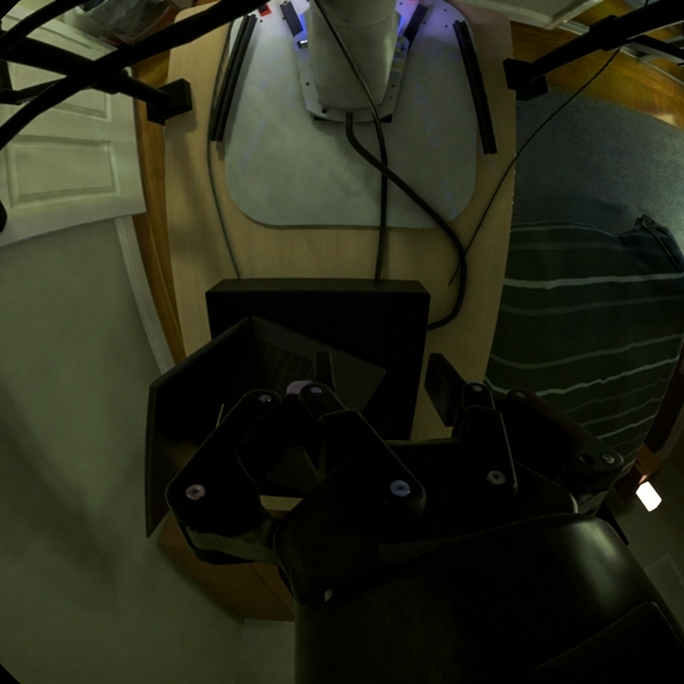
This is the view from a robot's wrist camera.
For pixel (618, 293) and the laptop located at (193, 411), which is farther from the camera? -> Pixel (618, 293).
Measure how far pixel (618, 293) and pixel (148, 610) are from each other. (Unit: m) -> 2.596 m.
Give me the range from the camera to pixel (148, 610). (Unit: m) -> 0.909 m.
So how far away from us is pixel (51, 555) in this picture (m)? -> 0.580 m.
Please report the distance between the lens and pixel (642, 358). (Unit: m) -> 1.208 m.
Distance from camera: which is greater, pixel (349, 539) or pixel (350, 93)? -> Pixel (350, 93).
